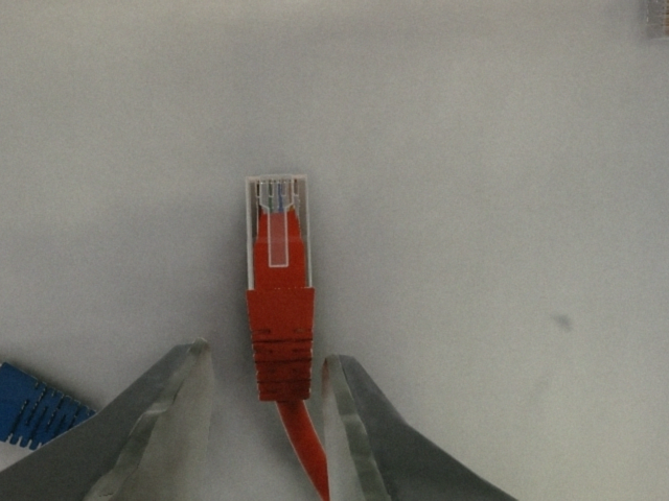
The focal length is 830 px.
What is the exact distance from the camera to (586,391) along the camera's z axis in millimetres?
175

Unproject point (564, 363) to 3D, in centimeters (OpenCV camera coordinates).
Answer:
(4.8, 2.4, 17.3)

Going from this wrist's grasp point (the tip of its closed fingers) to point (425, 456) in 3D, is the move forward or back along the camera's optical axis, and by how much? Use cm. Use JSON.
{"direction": "back", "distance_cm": 4.6}

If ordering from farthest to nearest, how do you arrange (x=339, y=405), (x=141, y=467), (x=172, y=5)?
(x=172, y=5) > (x=339, y=405) > (x=141, y=467)

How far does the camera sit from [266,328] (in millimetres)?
154

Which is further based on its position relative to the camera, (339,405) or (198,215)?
(198,215)

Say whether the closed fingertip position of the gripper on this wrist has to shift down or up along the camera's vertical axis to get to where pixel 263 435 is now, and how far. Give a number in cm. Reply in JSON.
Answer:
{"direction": "down", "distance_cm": 2.4}

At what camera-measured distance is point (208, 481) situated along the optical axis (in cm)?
17.5

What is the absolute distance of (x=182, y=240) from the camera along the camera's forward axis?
0.165 m

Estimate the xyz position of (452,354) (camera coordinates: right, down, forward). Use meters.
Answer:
(0.024, 0.022, 0.172)

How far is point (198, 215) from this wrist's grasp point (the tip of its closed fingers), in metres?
0.035

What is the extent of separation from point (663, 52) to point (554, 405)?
75 mm

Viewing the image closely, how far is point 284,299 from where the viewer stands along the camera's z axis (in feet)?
0.506

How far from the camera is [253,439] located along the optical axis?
6.83 inches

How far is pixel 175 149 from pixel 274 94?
2.2cm

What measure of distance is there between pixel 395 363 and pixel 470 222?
33mm

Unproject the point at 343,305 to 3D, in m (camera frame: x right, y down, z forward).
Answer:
(0.002, 0.011, 0.169)

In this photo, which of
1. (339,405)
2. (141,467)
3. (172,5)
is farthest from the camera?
(172,5)

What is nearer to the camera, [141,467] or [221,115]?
[141,467]

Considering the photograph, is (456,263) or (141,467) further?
(456,263)

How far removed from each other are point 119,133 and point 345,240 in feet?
0.162

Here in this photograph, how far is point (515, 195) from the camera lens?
16.7 cm

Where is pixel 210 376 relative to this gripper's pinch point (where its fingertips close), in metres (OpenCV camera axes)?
(-0.010, 0.007, 0.004)

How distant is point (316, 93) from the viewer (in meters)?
0.161

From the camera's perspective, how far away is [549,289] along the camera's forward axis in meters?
0.170

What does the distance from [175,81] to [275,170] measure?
0.026 m

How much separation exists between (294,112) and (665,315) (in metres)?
0.087
